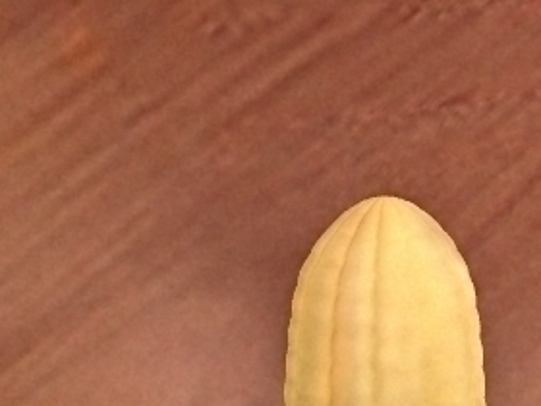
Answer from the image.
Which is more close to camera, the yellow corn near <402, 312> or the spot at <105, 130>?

The yellow corn near <402, 312>

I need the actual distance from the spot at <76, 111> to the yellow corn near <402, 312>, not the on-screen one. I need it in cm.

8.1 cm

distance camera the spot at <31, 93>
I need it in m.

0.143 m

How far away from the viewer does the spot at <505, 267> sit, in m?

0.132 m

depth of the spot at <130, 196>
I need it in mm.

143 mm

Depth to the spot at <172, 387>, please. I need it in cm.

14.7 cm

